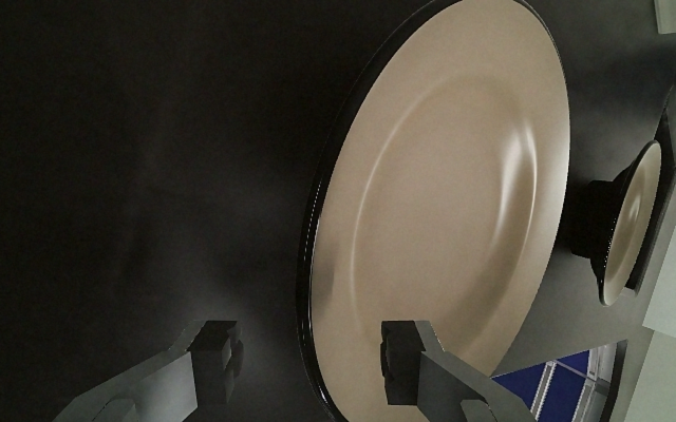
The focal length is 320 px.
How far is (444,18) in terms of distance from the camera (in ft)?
0.388

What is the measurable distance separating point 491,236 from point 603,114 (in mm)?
348

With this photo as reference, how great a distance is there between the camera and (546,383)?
148.2 centimetres

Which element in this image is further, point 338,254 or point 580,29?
point 580,29

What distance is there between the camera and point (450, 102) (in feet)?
0.540

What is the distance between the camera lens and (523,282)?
0.238 m

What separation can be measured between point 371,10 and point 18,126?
15.2cm

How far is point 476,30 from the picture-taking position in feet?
0.454

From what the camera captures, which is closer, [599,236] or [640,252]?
[599,236]

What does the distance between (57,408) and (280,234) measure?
0.337ft

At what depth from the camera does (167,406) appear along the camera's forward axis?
8.1 cm

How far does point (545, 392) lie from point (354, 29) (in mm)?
1876

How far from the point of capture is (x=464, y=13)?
0.126m

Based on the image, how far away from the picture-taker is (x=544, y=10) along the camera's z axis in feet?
0.894

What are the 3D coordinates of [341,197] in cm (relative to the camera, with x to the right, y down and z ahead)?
(0.1, -0.5, 11.1)

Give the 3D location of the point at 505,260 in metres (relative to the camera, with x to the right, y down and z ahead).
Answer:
(0.122, 0.036, 0.235)

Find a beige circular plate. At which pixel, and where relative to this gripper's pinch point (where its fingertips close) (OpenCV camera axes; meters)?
(595, 224), offset (0.338, -0.024, 0.305)

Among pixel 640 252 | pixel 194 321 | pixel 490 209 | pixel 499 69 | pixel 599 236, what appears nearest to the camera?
pixel 194 321
